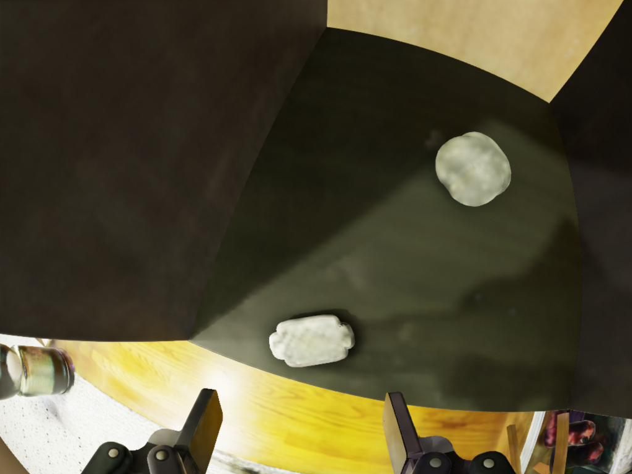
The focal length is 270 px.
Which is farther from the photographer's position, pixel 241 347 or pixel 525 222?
pixel 525 222

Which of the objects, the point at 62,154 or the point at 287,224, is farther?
the point at 287,224

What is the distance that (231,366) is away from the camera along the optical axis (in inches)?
32.69

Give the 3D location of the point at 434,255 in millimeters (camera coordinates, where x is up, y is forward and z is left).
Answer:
(-14, 191, -88)

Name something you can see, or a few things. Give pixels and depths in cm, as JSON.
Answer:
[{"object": "small stone", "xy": [466, 171], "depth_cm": 17.9}, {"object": "long pebble", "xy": [296, 347], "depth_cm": 15.6}]

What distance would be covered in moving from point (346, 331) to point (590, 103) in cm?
36.8

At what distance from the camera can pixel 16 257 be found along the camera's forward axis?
0.04 m

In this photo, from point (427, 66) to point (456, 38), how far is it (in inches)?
3.02

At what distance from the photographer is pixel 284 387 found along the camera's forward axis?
811 mm

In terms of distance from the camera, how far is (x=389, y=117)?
23.4cm

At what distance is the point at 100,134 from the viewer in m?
0.07

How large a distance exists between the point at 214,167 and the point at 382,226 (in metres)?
0.12

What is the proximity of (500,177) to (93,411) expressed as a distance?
1.44 meters

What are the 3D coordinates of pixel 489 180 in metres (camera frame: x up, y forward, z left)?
(0.041, 0.168, -0.125)

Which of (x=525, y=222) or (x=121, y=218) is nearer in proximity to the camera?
(x=121, y=218)

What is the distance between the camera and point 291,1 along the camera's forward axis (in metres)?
0.17

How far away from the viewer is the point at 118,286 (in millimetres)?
93

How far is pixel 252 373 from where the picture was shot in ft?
2.71
